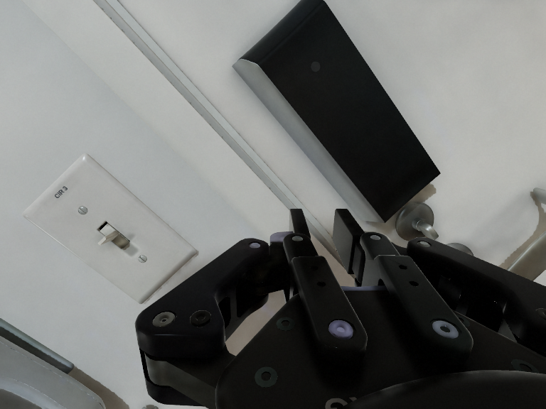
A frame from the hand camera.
Could you tell me how far apart the spot at (431, 48) and the light switch seen at (87, 202) really are in centimeters? Reply in plain English. Answer: That's roughly 31.1 cm.
Could you tell me how far apart the spot at (1, 261) and the spot at (133, 268) really are in centimeters? Reply in plain English. Answer: That's roughly 9.9 cm.
Could you tell me how far apart the spot at (510, 214) and the spot at (535, 17) really are in centimeters? Reply in plain English. Answer: That's roughly 18.4 cm.
